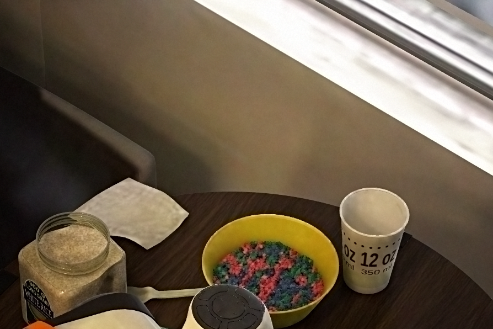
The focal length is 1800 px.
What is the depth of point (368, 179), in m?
3.04
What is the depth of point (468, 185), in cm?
287.7
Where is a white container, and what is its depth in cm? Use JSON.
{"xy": [371, 249], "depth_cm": 229.2}
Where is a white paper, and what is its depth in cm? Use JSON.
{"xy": [145, 203], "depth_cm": 246.5}
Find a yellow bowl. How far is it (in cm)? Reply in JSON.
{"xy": [230, 242], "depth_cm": 236.2}
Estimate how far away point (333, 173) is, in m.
3.10
